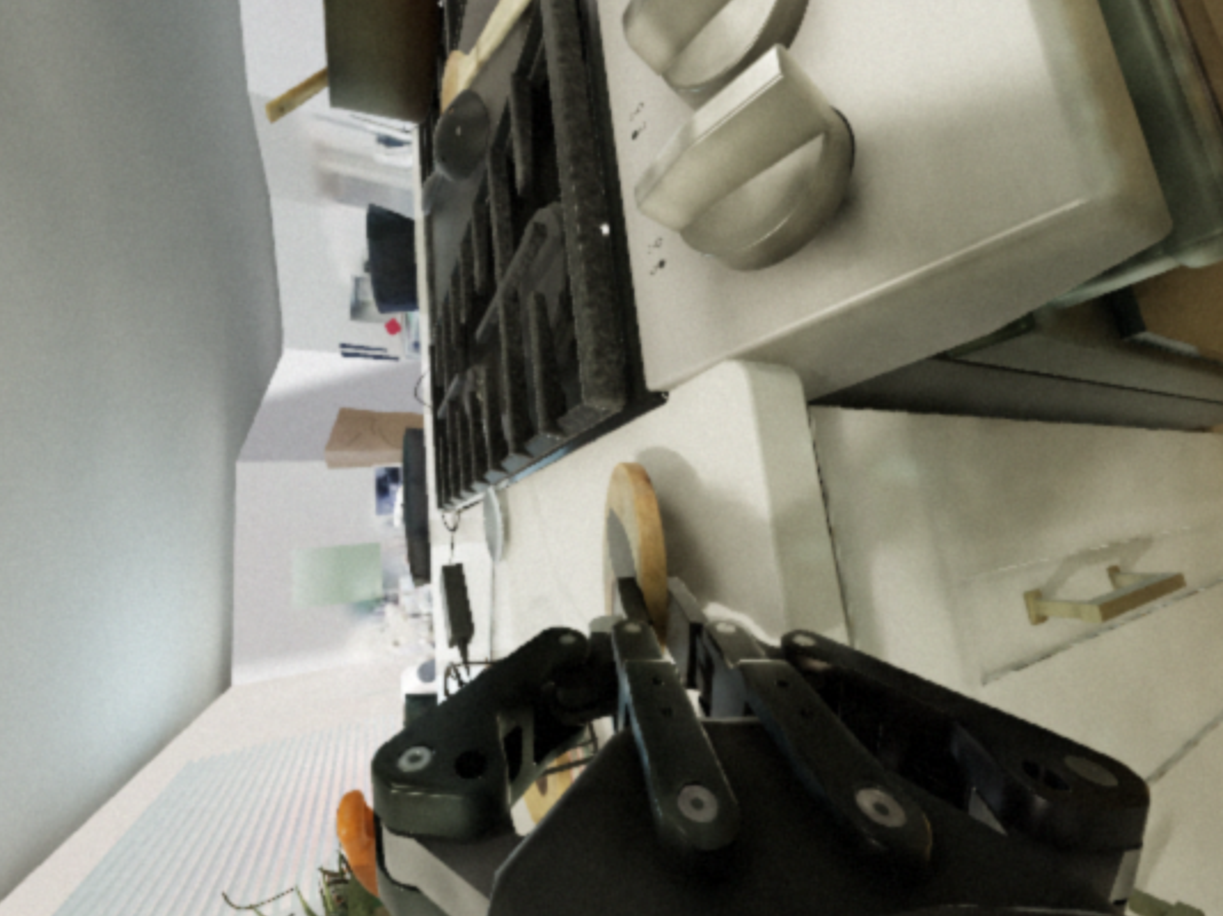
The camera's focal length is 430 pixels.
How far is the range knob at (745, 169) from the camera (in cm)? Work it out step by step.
Physical span ≈ 5.4 cm
Edges: (696, 111), (808, 242)
Span in pixels = √((808 - 696)² + (242 - 111)²) = 172 px
Depth = focal length · physical span / span in pixels = 430 · 5.4 / 172 = 13.5 cm
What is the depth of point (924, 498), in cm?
22.6
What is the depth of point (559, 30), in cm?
23.2
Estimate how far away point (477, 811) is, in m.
0.07
